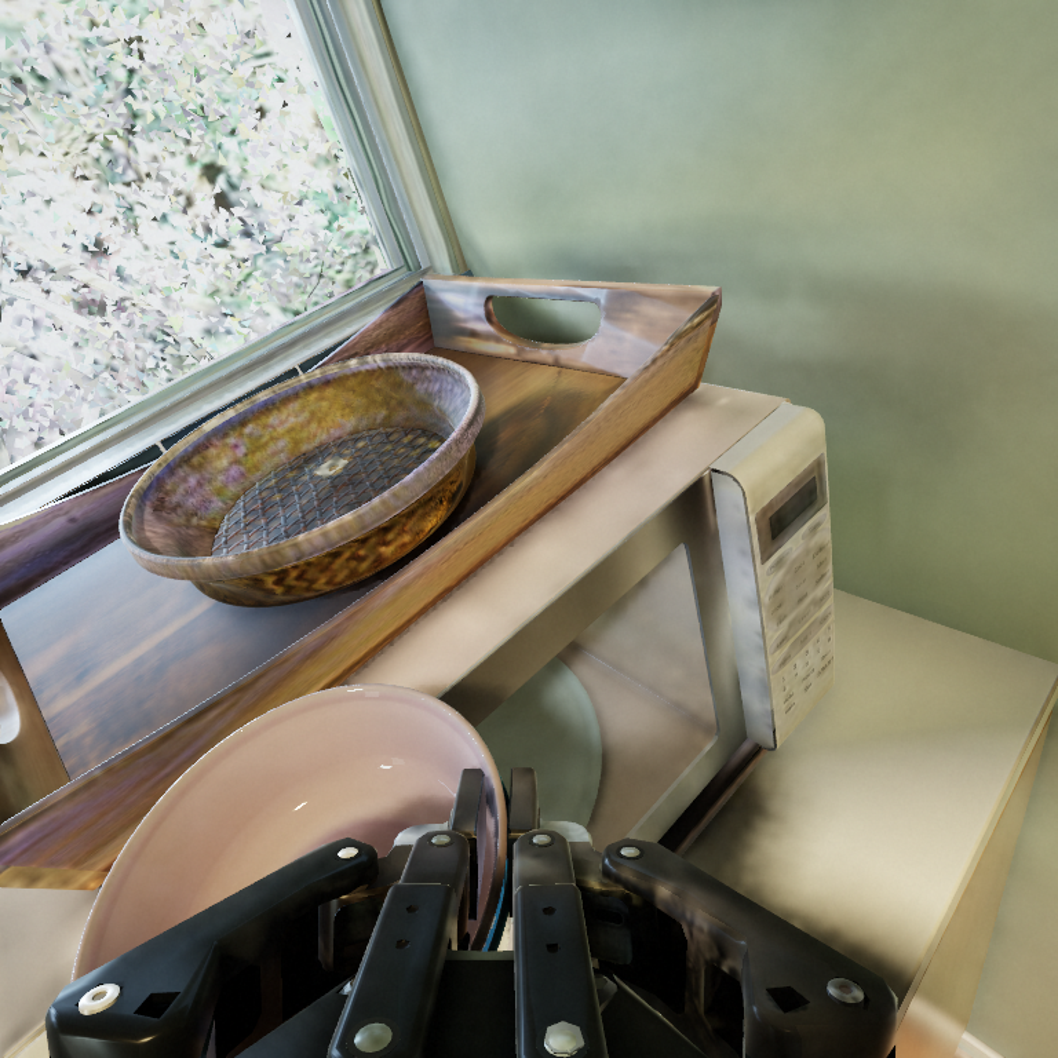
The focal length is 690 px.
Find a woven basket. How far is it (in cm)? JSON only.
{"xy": [197, 506], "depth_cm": 51.2}
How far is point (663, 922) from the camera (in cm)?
14.5
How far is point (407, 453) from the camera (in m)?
0.517
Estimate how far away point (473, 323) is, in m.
0.655
